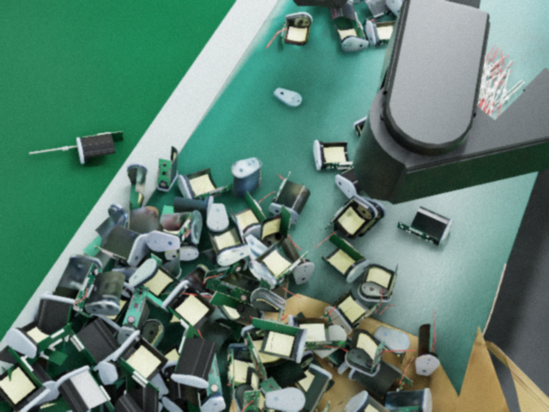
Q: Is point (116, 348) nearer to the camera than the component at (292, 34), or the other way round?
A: The closer one is point (116, 348).
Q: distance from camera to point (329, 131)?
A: Close to 1216 millimetres.
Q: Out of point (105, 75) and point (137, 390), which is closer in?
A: Point (137, 390) is closer to the camera.
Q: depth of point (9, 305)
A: About 1054 millimetres from the camera.
